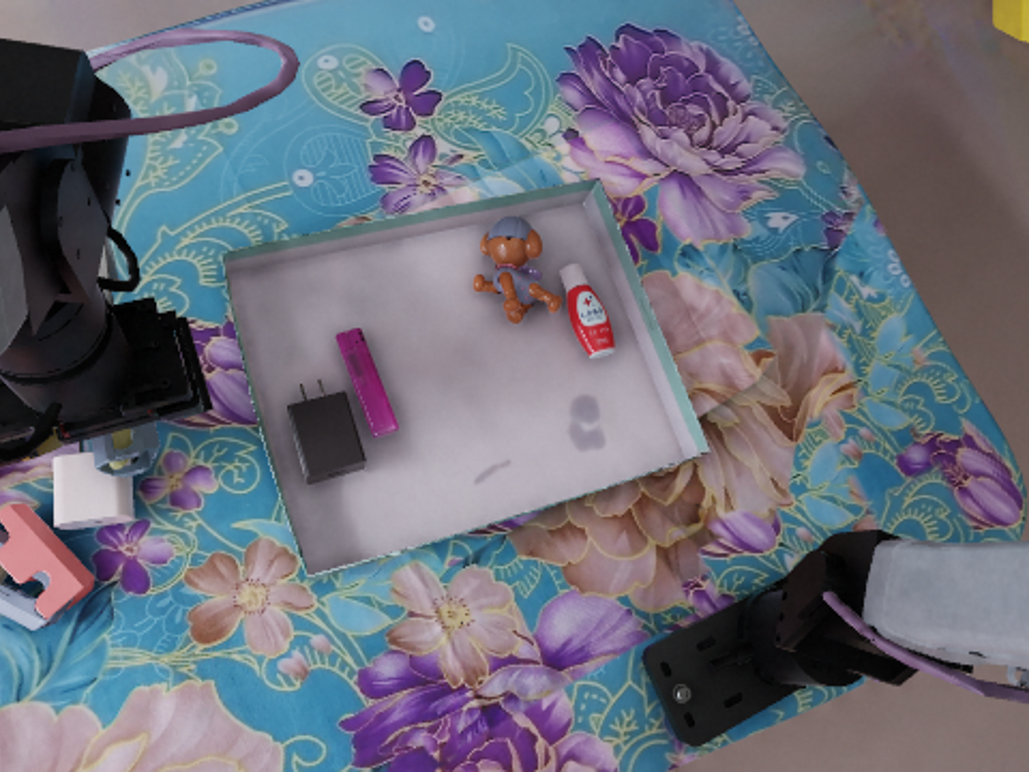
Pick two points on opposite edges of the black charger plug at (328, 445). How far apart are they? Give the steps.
Real size: about 5.3 cm
Edge pixels: (315, 399), (337, 475)
Apparent size = sqrt((337 - 315)^2 + (475 - 399)^2) = 79 px
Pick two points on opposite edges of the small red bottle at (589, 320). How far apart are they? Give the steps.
Real size: about 5.9 cm
Edge pixels: (572, 287), (607, 355)
Apparent size = sqrt((607 - 572)^2 + (355 - 287)^2) = 76 px
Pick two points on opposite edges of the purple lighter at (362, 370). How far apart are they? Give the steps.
Real size: about 8.2 cm
Edge pixels: (347, 330), (387, 435)
Apparent size = sqrt((387 - 347)^2 + (435 - 330)^2) = 112 px
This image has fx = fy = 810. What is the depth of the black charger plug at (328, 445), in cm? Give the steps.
Distance from the camera = focal length * real size / apparent size = 810 * 5.3 / 79 = 54.3 cm
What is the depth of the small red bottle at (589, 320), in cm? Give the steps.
Distance from the camera = focal length * real size / apparent size = 810 * 5.9 / 76 = 62.9 cm
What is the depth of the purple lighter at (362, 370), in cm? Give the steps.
Distance from the camera = focal length * real size / apparent size = 810 * 8.2 / 112 = 59.3 cm
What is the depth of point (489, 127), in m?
0.679
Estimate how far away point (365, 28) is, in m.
0.675
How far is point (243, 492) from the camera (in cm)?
54.8
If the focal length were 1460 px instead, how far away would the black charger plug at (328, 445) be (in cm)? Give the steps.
Distance from the camera = focal length * real size / apparent size = 1460 * 5.3 / 79 = 97.9 cm
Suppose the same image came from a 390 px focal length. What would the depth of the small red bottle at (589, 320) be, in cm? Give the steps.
Distance from the camera = focal length * real size / apparent size = 390 * 5.9 / 76 = 30.3 cm
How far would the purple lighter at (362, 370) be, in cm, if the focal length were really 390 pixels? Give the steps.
Distance from the camera = focal length * real size / apparent size = 390 * 8.2 / 112 = 28.6 cm
